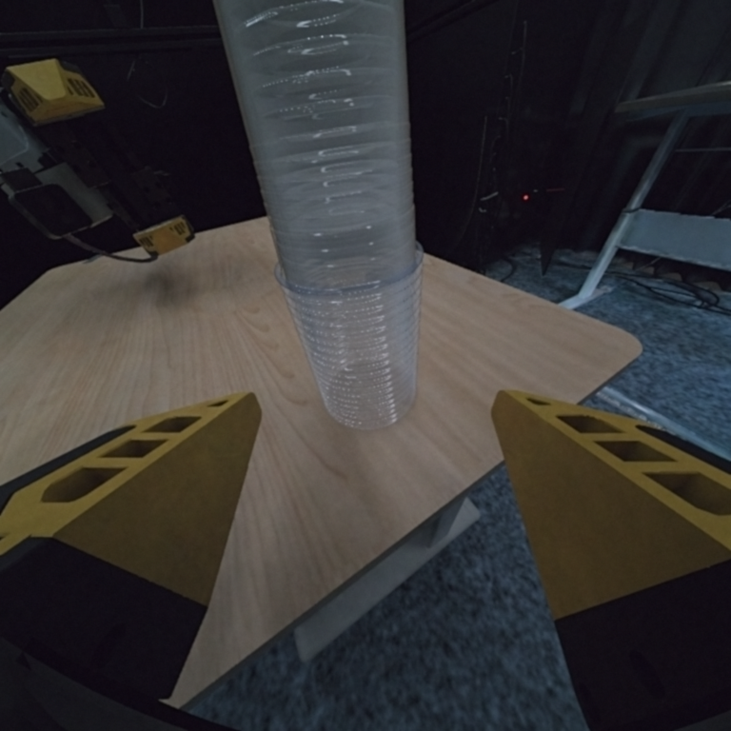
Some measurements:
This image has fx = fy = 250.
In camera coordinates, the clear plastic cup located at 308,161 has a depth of 7 cm.
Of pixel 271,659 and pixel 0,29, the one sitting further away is pixel 0,29.
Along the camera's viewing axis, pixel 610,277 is 137 cm out.
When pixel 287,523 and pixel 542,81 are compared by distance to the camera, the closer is pixel 287,523.
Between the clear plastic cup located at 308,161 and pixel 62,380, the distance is 33 cm.
